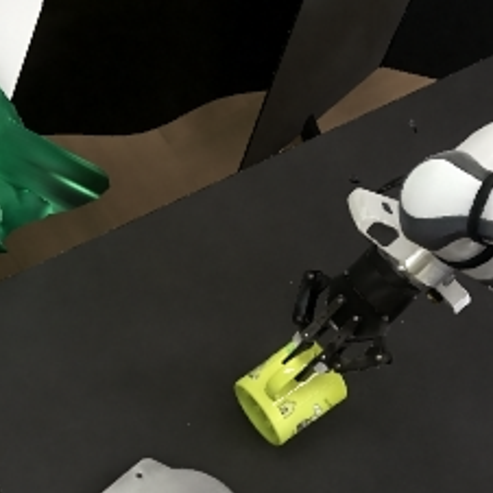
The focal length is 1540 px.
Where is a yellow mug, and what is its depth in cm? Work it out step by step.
Pixel: (286, 400)
Endpoints: (268, 360), (312, 420)
Size in pixels = √((312 − 268)² + (420 − 360)²) = 74 px
Real size ≈ 8.1 cm
Depth = focal length × real size / size in pixels = 1540 × 8.1 / 74 = 168.6 cm
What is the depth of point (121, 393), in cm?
174.6
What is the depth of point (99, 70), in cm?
263.8
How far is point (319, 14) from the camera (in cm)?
243.0
